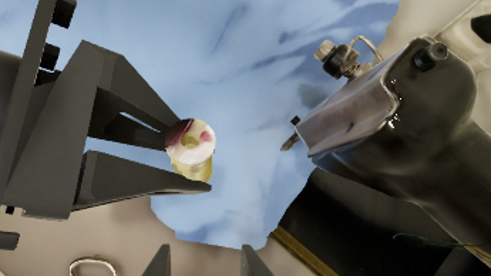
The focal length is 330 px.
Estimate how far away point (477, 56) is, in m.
0.342
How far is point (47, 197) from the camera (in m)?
0.113
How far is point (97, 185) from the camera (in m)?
0.124
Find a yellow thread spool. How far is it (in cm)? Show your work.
Position in the image: (192, 164)
Edges: (165, 145), (213, 151)
Apparent span = √((213 − 165)² + (151 − 145)²) = 48 px
Actual span ≈ 2.1 cm
Distance = focal length × actual span ÷ apparent span = 330 × 2.1 ÷ 48 = 14.4 cm
